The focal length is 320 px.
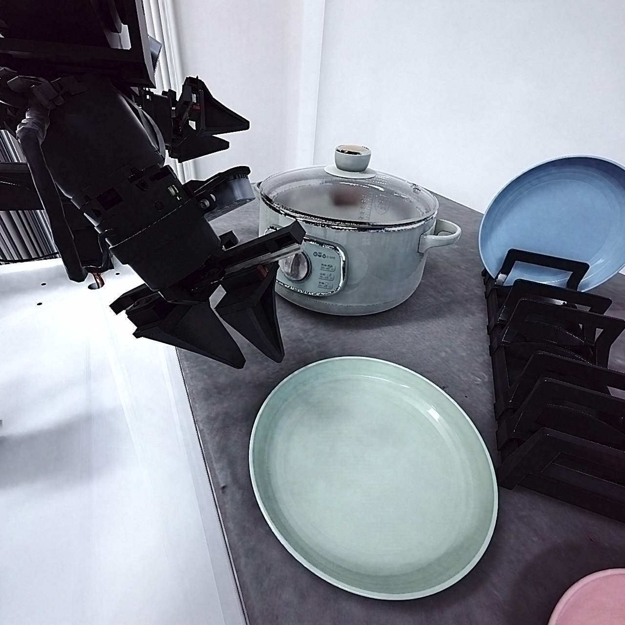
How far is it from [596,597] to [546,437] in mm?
99

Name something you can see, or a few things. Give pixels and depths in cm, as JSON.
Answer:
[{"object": "green plate", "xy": [358, 487], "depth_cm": 25.9}, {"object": "black plate rack", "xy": [553, 427], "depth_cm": 30.4}, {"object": "pot lid", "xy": [296, 191], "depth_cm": 38.1}]

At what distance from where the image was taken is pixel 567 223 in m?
0.466

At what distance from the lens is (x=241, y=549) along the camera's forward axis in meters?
0.225

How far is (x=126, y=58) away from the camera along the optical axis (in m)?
0.154

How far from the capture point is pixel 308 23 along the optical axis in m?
1.199

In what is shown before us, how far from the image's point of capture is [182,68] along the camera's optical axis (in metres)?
1.107

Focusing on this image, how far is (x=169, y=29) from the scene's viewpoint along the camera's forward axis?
1042 mm

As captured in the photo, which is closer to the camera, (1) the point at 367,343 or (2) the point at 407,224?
(2) the point at 407,224

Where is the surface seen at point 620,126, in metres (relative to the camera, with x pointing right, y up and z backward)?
(0.538, 0.325, -0.560)

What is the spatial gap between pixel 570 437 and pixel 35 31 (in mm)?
382

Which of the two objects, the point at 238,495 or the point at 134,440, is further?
the point at 134,440

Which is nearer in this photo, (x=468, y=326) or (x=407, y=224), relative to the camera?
(x=407, y=224)

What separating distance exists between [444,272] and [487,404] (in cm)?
28.1

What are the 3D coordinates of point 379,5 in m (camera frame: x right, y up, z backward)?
(0.201, 0.928, -0.968)

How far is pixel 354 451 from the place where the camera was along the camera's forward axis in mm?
282

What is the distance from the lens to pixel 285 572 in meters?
0.216

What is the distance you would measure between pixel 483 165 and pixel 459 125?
131 mm
